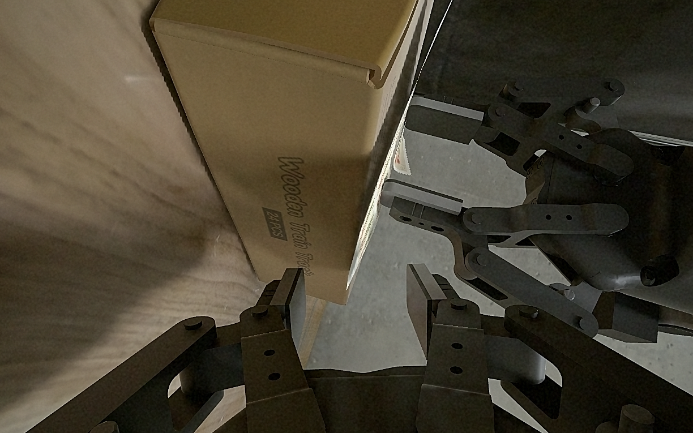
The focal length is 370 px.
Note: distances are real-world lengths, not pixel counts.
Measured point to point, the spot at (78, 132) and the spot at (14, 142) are sixteen millimetres apart.
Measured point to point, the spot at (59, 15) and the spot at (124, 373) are eighty-two millimetres apart.
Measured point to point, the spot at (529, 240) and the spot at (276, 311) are one hundred forty millimetres apart.
